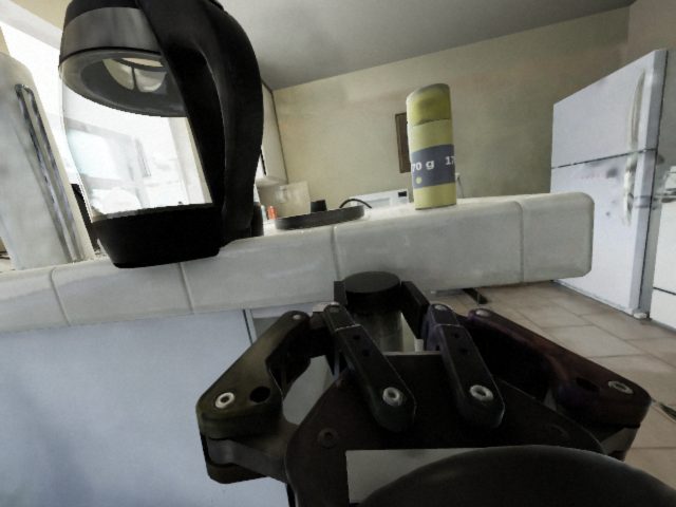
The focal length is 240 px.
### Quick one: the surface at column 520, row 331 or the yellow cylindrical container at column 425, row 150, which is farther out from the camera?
The yellow cylindrical container at column 425, row 150 lies farther out.

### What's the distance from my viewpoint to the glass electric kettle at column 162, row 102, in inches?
Roughly 7.5in.

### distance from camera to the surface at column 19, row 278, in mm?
It's roughly 260mm from the lens.

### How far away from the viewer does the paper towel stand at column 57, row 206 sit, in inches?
Looks like 13.0in.

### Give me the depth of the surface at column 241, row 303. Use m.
Depth: 0.234m.

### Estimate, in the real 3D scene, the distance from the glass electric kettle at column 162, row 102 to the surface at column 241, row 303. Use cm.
Approximately 18.1cm.

